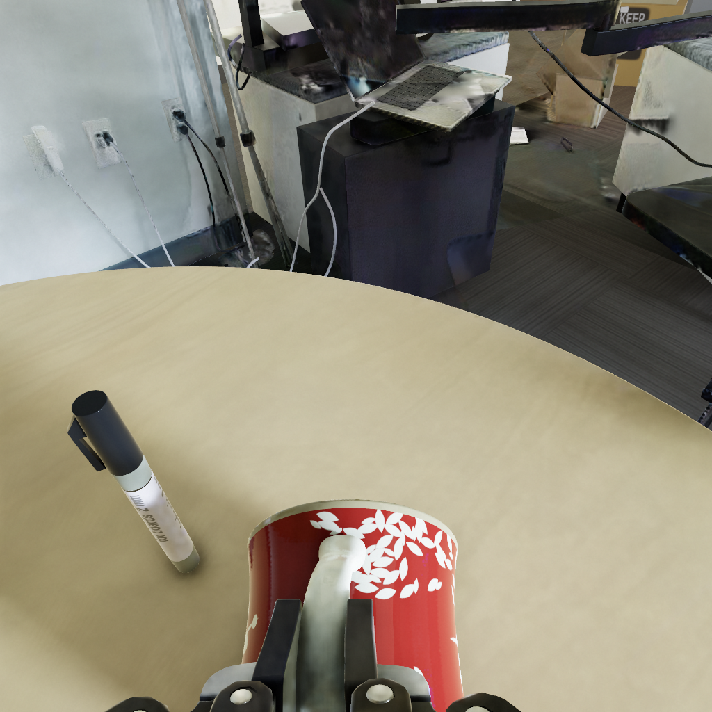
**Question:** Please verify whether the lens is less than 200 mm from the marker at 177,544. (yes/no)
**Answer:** No.

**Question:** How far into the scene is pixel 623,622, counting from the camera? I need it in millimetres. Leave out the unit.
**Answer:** 264

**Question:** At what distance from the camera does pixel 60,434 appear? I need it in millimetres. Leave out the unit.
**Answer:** 368

